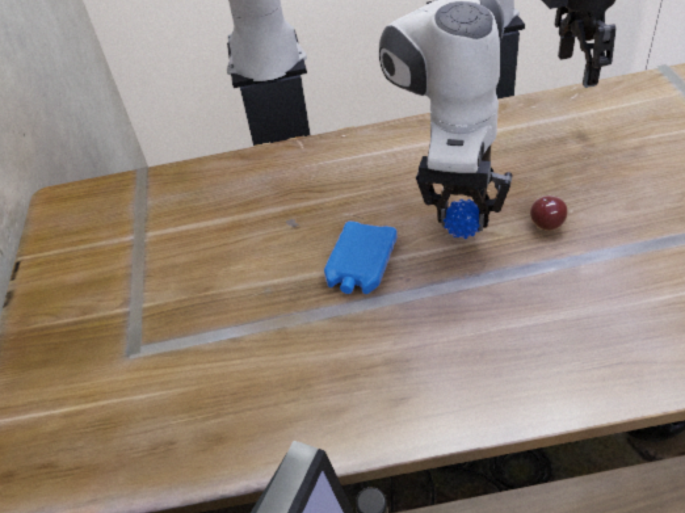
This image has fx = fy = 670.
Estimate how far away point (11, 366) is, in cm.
101.5
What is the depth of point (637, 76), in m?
1.313
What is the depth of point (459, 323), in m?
0.949
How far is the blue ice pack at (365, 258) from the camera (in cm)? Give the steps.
Actual size ≈ 8.9 cm
Edge pixels: (334, 247), (385, 266)
Size in pixels = √((385 − 334)² + (266 − 247)²) = 54 px
Depth = focal length × actual size ÷ size in pixels = 670 × 8.9 ÷ 54 = 110.4 cm
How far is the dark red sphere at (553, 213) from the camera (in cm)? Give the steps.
Actual size ≈ 5.4 cm
Edge pixels: (530, 213), (567, 213)
Size in pixels = 567 − 530 = 37 px
Depth = focal length × actual size ÷ size in pixels = 670 × 5.4 ÷ 37 = 97.8 cm
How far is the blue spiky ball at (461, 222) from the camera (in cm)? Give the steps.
Actual size ≈ 5.8 cm
Edge pixels: (461, 199), (461, 237)
Size in pixels = 237 − 199 = 38 px
Depth = focal length × actual size ÷ size in pixels = 670 × 5.8 ÷ 38 = 102.3 cm
